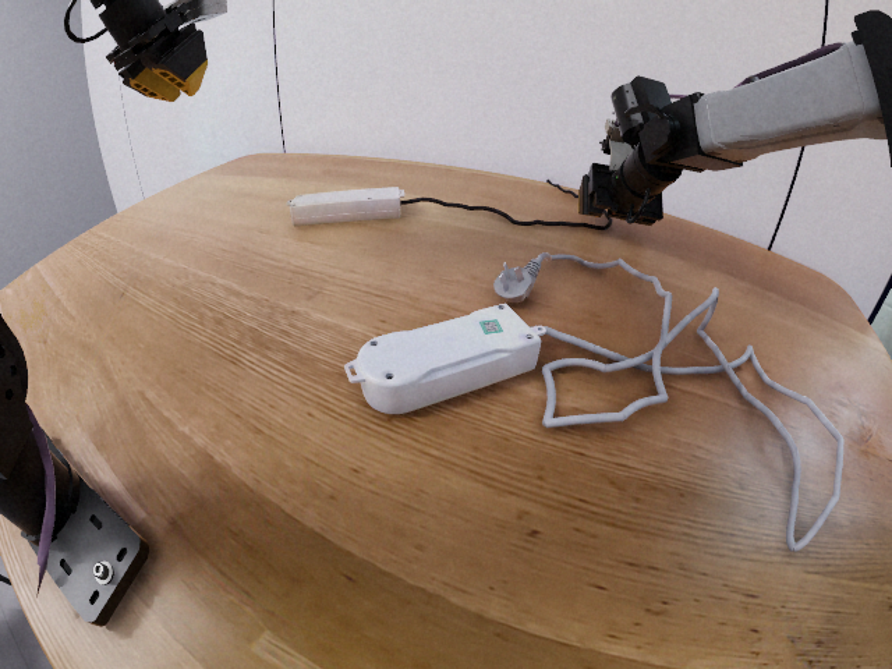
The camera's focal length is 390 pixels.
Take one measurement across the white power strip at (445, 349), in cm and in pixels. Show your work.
Actual span ≈ 5.5 cm
Opposite edges: (436, 323), (460, 394)
Span in the image = √((460 − 436)² + (394 − 323)²) = 75 px
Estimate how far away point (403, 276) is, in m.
0.40
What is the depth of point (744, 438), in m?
0.24
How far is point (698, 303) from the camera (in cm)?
38.3
